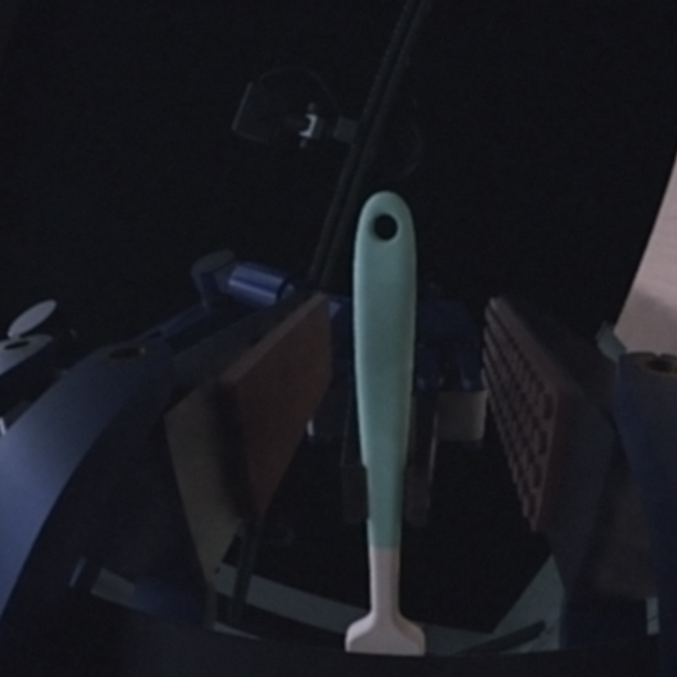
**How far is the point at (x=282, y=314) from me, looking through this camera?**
79 mm.

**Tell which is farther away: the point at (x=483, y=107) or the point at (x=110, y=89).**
The point at (x=110, y=89).

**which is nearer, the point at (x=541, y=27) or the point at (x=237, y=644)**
The point at (x=237, y=644).

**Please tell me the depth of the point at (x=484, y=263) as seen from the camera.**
1079 mm.

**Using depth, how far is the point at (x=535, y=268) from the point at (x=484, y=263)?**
134 mm.

